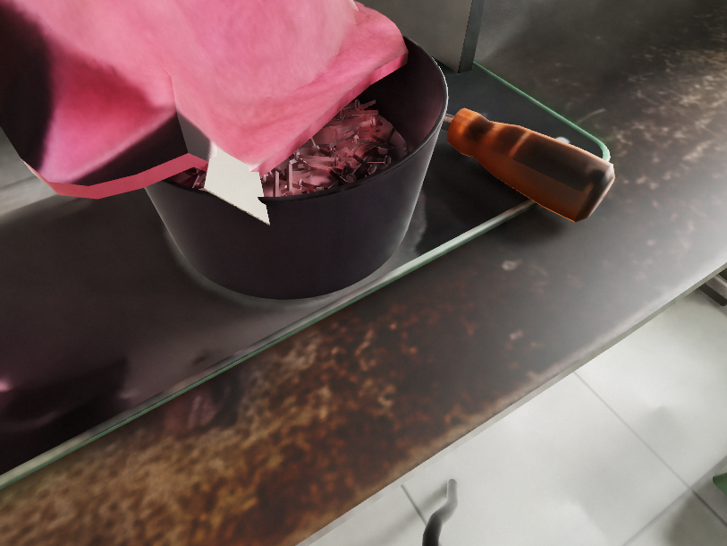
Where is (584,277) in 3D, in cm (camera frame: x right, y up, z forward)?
(12.6, -0.2, 26.6)

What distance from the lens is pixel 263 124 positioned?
0.677 ft

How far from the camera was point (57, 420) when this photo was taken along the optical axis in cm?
20.4

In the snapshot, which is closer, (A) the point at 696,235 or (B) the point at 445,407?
(B) the point at 445,407

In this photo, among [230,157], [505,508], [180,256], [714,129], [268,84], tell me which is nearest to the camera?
[230,157]

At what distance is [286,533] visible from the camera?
0.18 metres

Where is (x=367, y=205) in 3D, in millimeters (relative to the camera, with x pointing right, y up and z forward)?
(1, 31, 200)

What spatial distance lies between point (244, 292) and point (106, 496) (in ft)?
0.38

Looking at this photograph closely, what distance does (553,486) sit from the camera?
35.31 inches

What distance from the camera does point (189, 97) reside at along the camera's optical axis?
179 mm

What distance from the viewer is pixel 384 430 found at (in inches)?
8.34

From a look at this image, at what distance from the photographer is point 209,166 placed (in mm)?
169

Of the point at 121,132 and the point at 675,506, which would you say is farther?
the point at 675,506

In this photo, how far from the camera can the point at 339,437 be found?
20.9 centimetres

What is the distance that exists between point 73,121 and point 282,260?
103 millimetres

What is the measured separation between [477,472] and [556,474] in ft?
0.51

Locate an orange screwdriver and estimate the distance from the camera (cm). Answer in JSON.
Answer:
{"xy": [537, 174], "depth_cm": 27.6}

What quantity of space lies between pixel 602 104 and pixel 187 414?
0.37 metres
